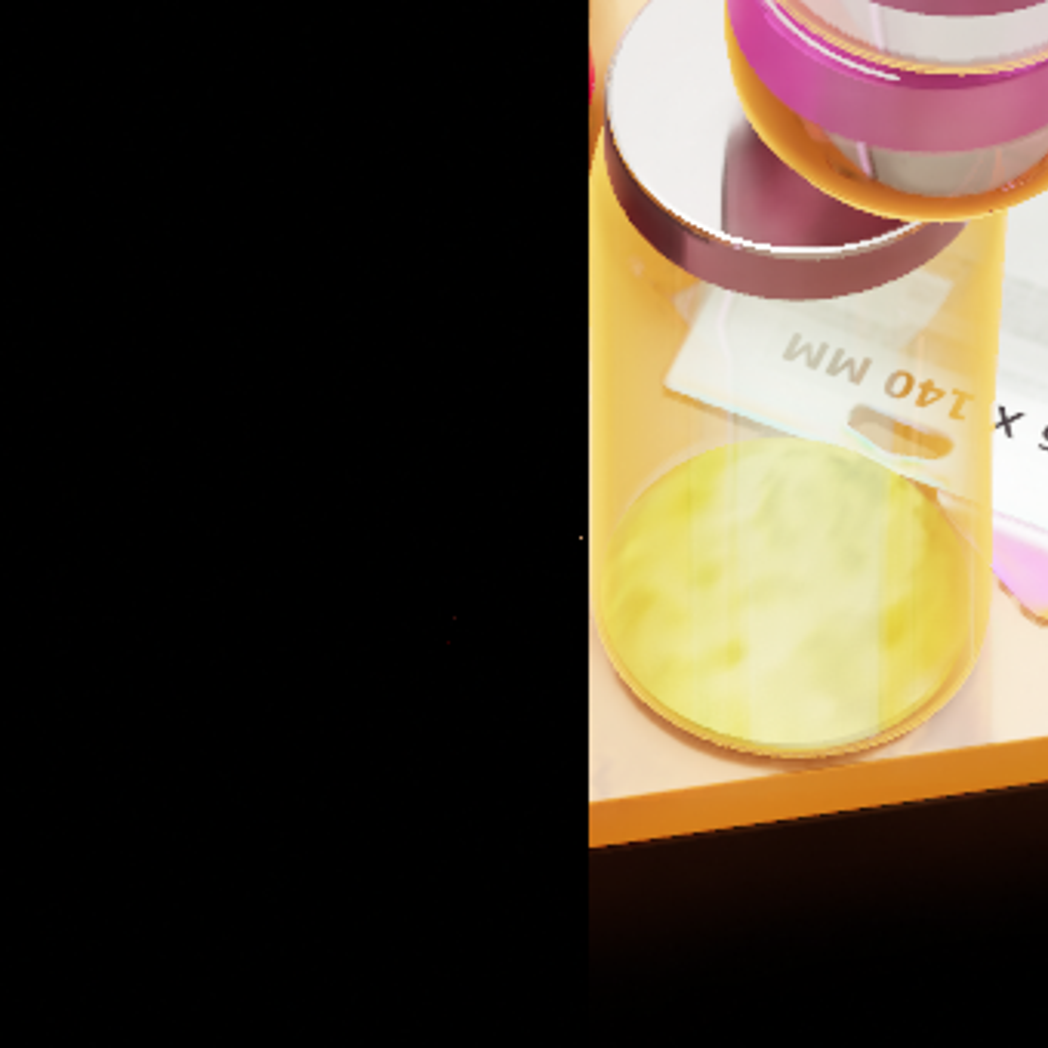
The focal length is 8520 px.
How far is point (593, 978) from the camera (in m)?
2.151
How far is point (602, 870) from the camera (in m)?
2.109
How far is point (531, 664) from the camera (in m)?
1.724
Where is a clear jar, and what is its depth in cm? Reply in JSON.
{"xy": [793, 479], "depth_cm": 198.8}
